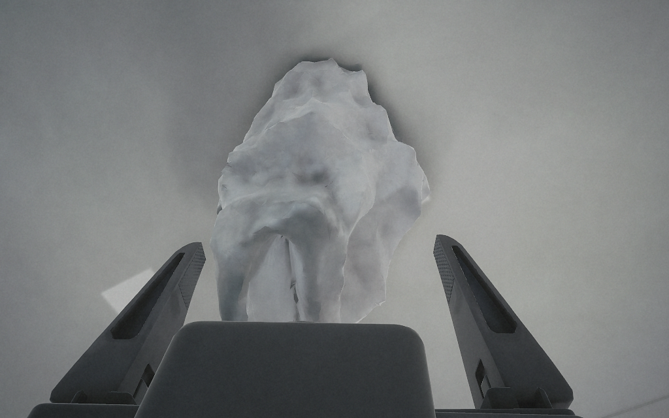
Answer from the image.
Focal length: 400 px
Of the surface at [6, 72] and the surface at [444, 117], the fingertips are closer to the surface at [444, 117].
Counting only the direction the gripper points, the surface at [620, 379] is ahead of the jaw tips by 0.9in.
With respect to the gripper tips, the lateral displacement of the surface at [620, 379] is 7.3in right.
